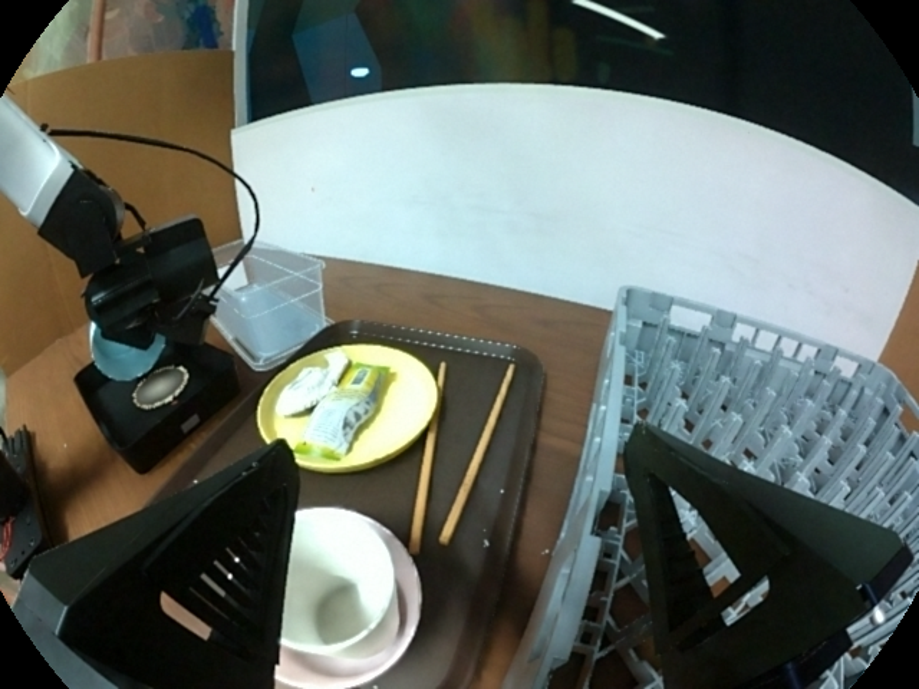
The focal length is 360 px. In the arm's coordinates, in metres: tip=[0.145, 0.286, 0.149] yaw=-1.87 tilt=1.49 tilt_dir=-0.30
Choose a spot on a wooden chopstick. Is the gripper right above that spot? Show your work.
Wooden chopstick: pixel (448, 534)
Spot straight below the gripper: (454, 620)
Offset right in the image ≈ -0.004 m
Offset up in the image ≈ 0.066 m
Image right, in the arm's axes = (cos(yaw), sin(yaw)) = (cos(-1.87), sin(-1.87)) = (-0.295, -0.956)
Image up, in the arm's axes = (-sin(yaw), cos(yaw)) = (0.956, -0.295)
Move = offset right * image right + offset up * image up = -0.004 * (-0.295, -0.956) + 0.066 * (0.956, -0.295) = (0.064, -0.016) m
Target = tip + move = (0.145, 0.286) + (0.064, -0.016) = (0.209, 0.270) m
Distance to move = sqrt(0.064^2 + (-0.016)^2) = 0.066 m
Lined up (within 0.02 m)? 0.066 >= 0.02, so no
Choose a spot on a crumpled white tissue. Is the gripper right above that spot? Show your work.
Crumpled white tissue: pixel (302, 395)
Spot straight below the gripper: (454, 620)
Offset right in the image ≈ -0.158 m
Offset up in the image ≈ 0.209 m
Image right, in the arm's axes = (cos(yaw), sin(yaw)) = (cos(-1.87), sin(-1.87)) = (-0.295, -0.956)
Image up, in the arm's axes = (-sin(yaw), cos(yaw)) = (0.956, -0.295)
Move = offset right * image right + offset up * image up = -0.158 * (-0.295, -0.956) + 0.209 * (0.956, -0.295) = (0.246, 0.089) m
Target = tip + move = (0.145, 0.286) + (0.246, 0.089) = (0.391, 0.375) m
Distance to move = sqrt(0.246^2 + 0.089^2) = 0.262 m
Lined up (within 0.02 m)? 0.262 >= 0.02, so no
